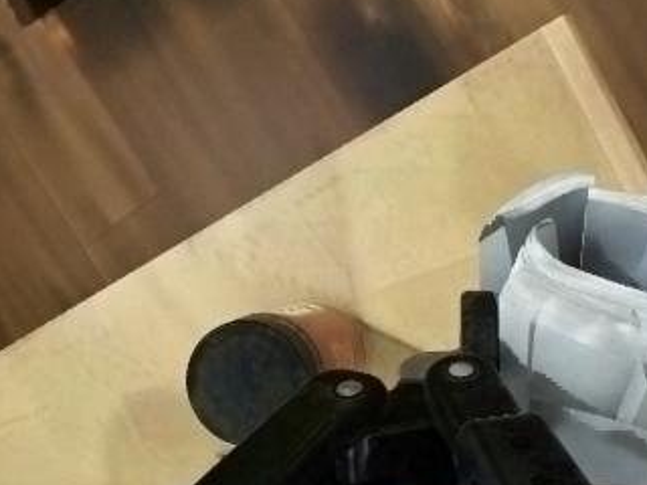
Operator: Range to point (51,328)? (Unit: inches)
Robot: 24.0 in
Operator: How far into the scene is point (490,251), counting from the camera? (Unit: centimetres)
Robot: 15.6 cm
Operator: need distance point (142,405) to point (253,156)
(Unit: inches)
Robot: 32.0 in
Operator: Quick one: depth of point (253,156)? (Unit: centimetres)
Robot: 135.4 cm
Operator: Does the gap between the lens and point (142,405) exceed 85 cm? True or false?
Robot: false
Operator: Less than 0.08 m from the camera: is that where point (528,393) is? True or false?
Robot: false
